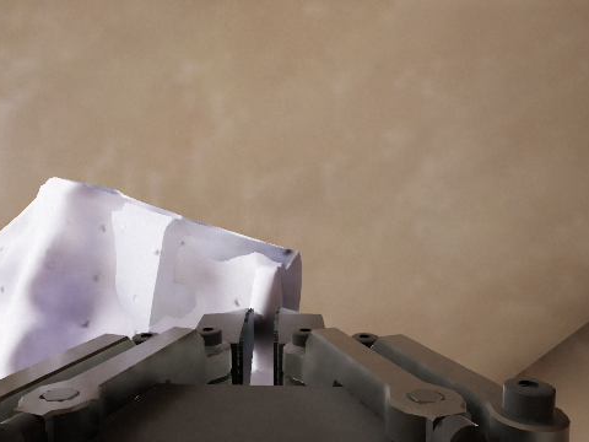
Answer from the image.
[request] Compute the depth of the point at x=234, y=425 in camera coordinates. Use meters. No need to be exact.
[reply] Around 0.08 meters.
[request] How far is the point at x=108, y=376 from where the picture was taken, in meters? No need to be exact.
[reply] Around 0.08 meters.
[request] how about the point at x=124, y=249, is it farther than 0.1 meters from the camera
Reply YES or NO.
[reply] YES.
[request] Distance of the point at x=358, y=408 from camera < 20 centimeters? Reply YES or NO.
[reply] YES.
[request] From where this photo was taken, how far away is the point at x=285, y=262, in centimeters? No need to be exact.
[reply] Around 19 centimeters.
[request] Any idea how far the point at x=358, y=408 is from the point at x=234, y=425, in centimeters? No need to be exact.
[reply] Around 2 centimeters.
